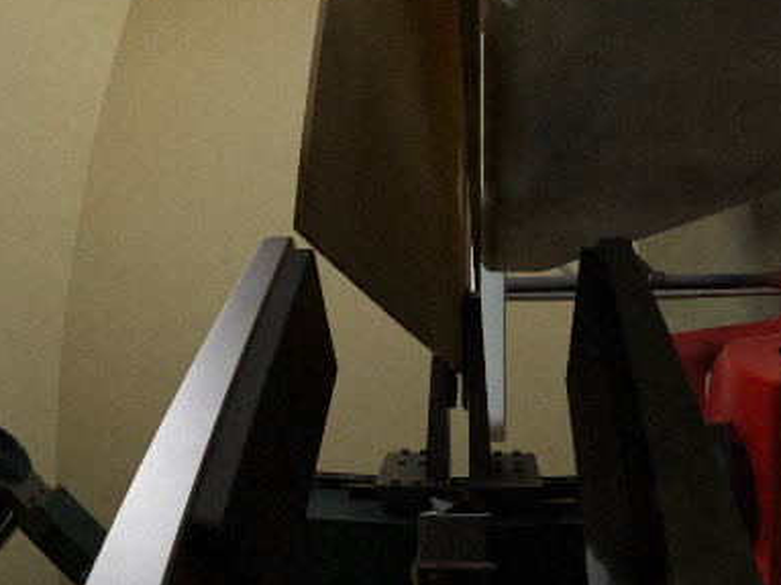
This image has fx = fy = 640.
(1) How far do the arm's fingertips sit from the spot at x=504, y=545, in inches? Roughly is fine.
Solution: 7in
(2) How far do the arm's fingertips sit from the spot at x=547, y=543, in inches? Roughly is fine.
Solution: 7in
